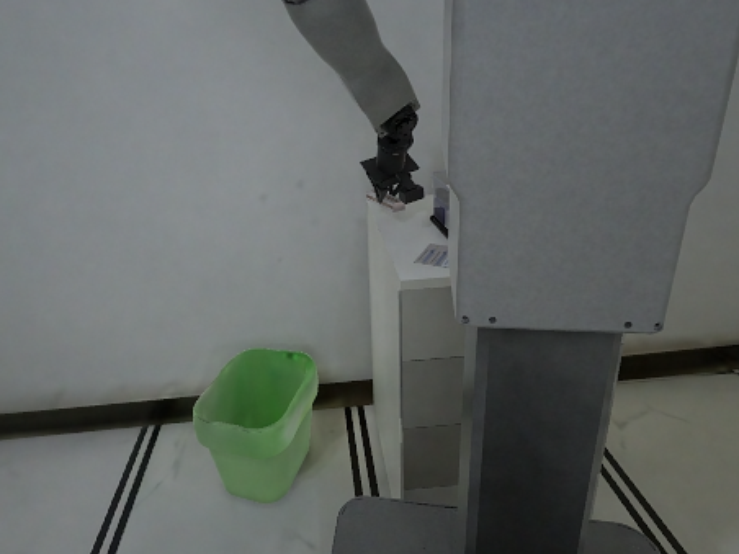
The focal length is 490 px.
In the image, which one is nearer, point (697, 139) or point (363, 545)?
point (697, 139)

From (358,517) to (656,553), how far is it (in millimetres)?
456

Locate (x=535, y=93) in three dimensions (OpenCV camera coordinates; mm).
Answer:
(116, -131, 353)

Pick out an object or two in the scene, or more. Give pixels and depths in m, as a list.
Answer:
- green bin (239, 433): 1.078 m

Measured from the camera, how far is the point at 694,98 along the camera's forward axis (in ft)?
1.139

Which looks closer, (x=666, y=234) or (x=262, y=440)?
(x=666, y=234)

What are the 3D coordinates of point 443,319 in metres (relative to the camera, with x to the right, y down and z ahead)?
(0.122, 0.068, 0.863)

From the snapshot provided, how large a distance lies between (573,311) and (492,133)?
0.164m

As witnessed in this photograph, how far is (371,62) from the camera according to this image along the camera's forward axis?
73.9 cm

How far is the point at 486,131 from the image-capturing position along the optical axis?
1.206 feet

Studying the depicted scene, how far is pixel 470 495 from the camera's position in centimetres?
56.6

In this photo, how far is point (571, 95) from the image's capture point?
1.154ft

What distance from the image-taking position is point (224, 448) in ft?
3.633

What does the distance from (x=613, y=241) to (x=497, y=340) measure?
13.1 cm

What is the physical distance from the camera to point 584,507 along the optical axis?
544mm

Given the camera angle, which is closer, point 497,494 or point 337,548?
point 497,494

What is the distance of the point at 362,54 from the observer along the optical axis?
28.09 inches

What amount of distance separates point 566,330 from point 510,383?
7.2cm
